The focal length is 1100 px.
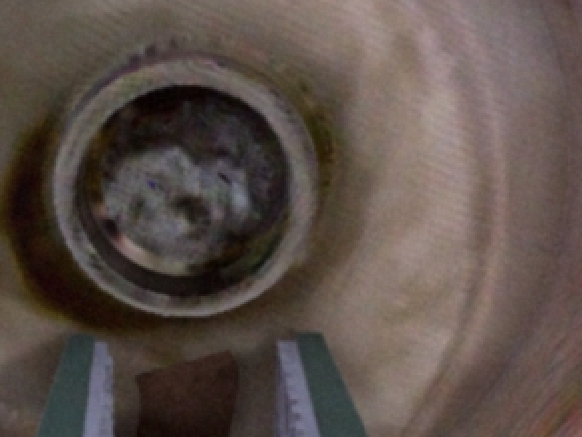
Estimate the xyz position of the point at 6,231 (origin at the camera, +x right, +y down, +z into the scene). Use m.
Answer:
(-0.048, 0.002, 0.184)

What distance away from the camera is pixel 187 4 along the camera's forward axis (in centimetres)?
17.8

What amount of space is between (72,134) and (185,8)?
0.028 m

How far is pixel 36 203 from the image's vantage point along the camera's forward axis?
0.602ft

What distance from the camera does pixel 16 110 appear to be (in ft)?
0.587

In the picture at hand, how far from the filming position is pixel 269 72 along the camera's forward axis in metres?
0.182

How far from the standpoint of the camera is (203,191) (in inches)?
7.27

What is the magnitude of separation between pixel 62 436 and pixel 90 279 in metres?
0.037

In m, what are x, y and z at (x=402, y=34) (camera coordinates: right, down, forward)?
(0.018, -0.030, 0.183)

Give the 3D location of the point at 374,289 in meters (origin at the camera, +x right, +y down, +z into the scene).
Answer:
(0.014, 0.012, 0.194)

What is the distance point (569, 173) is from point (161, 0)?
75 millimetres

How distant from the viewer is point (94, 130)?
0.571ft

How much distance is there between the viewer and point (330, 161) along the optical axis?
0.615 feet

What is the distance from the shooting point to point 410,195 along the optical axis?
0.191m

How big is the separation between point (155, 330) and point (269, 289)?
0.069 ft

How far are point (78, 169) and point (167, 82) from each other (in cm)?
2.0

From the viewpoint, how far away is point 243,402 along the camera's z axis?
0.197m
